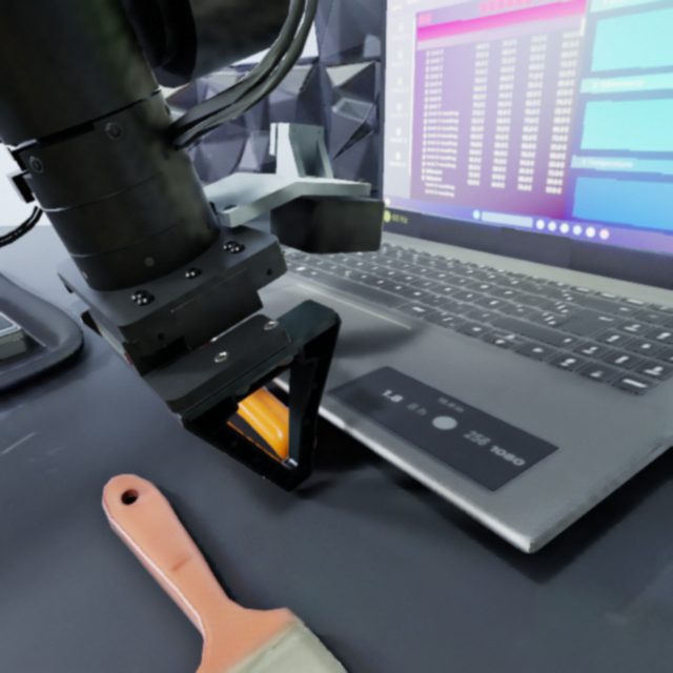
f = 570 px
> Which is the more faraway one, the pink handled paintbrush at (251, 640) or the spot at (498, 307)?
spot at (498, 307)
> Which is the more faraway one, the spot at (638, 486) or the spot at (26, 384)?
spot at (26, 384)
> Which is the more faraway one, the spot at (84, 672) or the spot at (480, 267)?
spot at (480, 267)
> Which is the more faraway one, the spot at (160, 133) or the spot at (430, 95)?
spot at (430, 95)
